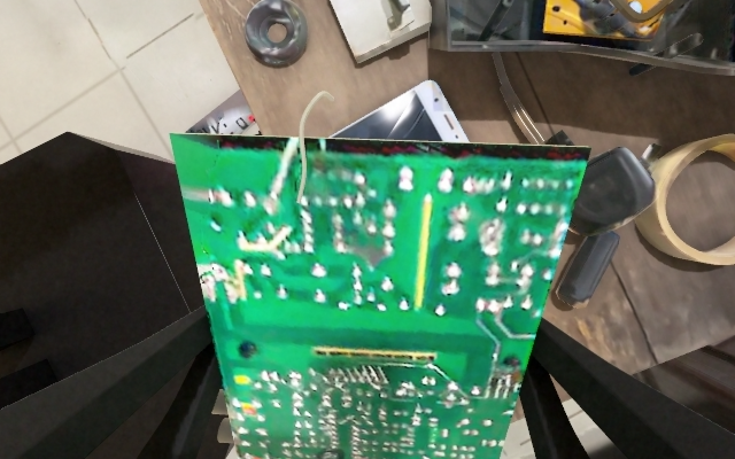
<question>The dark rounded bar — how long is it in centimetres? Tell me briefly.</question>
<answer>I'd put the dark rounded bar at 5.5 centimetres.</answer>
<question>Compare the depth of the green circuit board seen at column 326, row 292 and the black power plug seen at column 613, row 186. Which is farther? Tell me briefly.</question>
<answer>My answer is the black power plug.</answer>
<question>The masking tape roll seen at column 659, row 234 and the black power plug seen at column 613, row 186: distance in centimetres? Tell me briefly.</question>
<answer>Straight line: 5.0 centimetres.</answer>
